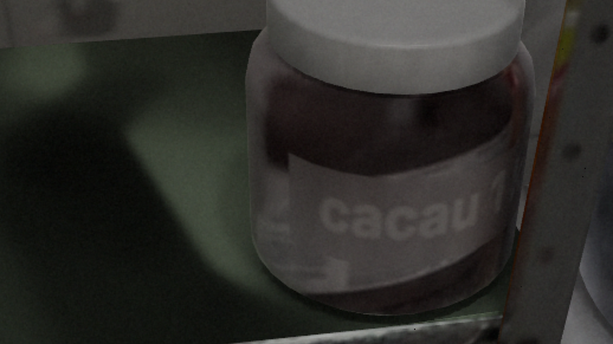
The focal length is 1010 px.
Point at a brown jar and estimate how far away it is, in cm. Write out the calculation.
Pixel: (404, 225)
Edges: (248, 167), (521, 182)
Span in pixels = √((521 − 248)² + (182 − 167)²) = 273 px
Real span ≈ 10.7 cm
Depth = focal length × real span ÷ span in pixels = 1010 × 10.7 ÷ 273 = 39.6 cm
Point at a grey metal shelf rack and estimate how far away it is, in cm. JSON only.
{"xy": [552, 206], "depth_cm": 38.4}
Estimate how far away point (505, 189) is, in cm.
39.3
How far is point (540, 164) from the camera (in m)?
0.372
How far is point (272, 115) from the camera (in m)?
0.372
